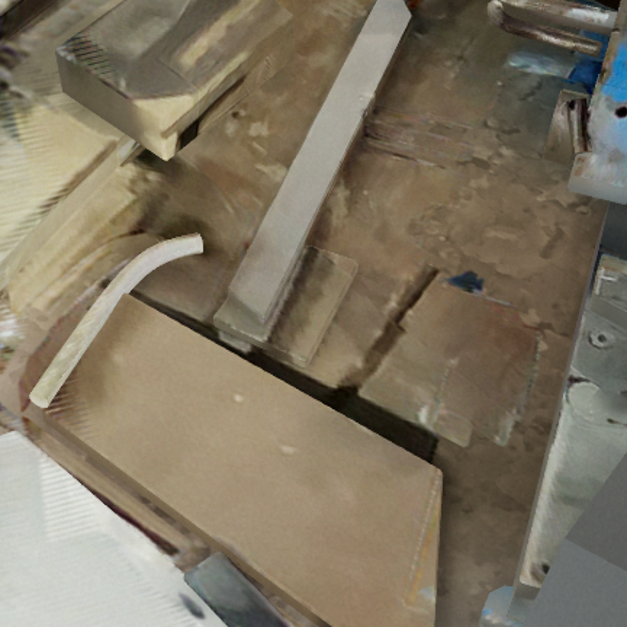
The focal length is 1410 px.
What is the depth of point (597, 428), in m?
0.53
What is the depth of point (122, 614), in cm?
52.7
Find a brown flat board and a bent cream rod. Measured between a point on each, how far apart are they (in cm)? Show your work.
Brown flat board: at (183, 395), depth ≈ 57.5 cm
Bent cream rod: at (77, 347), depth ≈ 58.3 cm
Difference across the image ≈ 4.8 cm
Depth difference = 58.3 - 57.5 = 0.8 cm
Total distance = √(difference across the image² + depth difference²) = √(4.8² + 0.8²) = 4.9 cm
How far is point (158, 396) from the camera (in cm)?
57.5
